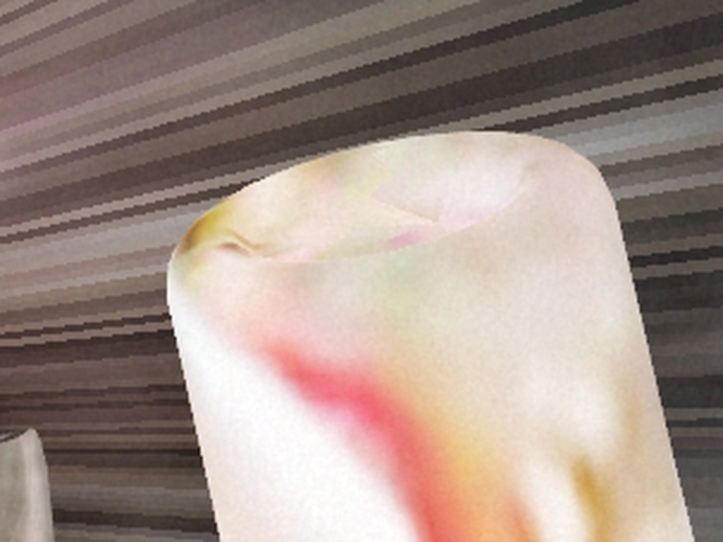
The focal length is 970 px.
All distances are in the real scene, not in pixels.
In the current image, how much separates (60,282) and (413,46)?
1.55 inches

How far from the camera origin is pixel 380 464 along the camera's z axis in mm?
62

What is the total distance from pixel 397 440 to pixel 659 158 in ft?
0.179

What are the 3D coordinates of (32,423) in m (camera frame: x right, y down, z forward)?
(-0.032, 0.015, 0.096)

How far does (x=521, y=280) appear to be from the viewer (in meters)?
0.060

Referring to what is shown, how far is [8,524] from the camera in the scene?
64 mm

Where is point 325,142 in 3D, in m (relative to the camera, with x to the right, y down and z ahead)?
(-0.003, -0.012, 0.091)

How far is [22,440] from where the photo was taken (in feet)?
0.224

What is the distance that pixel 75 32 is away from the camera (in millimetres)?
81

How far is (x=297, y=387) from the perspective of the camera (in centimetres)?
6.1

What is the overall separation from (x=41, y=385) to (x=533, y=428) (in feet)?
0.173

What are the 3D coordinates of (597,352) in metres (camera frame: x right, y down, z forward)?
(0.016, 0.005, 0.065)

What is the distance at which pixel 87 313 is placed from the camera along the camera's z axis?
3.64 inches

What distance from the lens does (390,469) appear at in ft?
0.202

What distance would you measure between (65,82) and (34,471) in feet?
0.106

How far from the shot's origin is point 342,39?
0.087m
